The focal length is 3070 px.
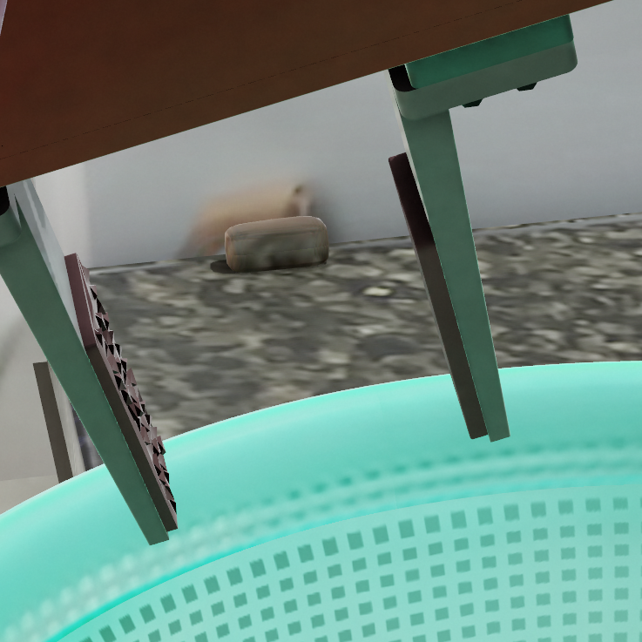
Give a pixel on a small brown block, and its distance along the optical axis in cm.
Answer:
(259, 241), 105.1 cm

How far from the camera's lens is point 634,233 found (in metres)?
1.073

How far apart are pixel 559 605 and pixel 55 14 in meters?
0.305

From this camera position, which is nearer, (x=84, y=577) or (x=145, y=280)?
(x=84, y=577)

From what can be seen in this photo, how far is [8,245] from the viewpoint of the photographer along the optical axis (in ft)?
1.459

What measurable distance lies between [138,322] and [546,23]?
602mm

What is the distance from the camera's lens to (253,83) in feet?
1.356

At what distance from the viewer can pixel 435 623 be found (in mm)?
666

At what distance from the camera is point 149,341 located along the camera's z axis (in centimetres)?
99.6

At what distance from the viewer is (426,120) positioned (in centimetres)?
44.4

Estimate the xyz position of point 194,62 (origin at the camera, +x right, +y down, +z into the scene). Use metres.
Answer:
(-0.017, -0.034, 0.408)

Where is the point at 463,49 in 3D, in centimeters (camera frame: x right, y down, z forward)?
(2.0, -3.7, 42.1)

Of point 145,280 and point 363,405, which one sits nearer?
point 363,405

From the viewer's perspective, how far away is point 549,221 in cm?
109.1

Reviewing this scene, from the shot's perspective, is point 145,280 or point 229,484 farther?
point 145,280

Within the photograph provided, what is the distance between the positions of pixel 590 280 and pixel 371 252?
0.083m

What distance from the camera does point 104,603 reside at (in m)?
0.624

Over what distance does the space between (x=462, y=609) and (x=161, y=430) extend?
0.884ft
